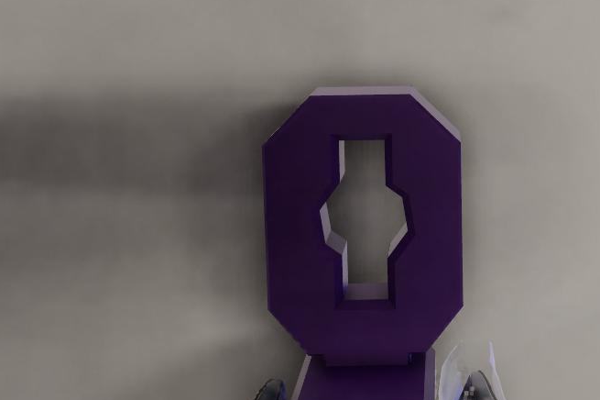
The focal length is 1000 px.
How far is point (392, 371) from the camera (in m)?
0.101
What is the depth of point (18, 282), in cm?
12.8
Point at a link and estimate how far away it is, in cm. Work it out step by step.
Pixel: (402, 318)
Edge pixels: (265, 251), (462, 247)
Size in the image = √((462 − 265)² + (251 − 247)²) = 197 px
True size ≈ 2.0 cm
Depth = focal length × true size / size in the image = 1000 × 2.0 / 197 = 10.2 cm
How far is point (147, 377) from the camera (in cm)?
13.0
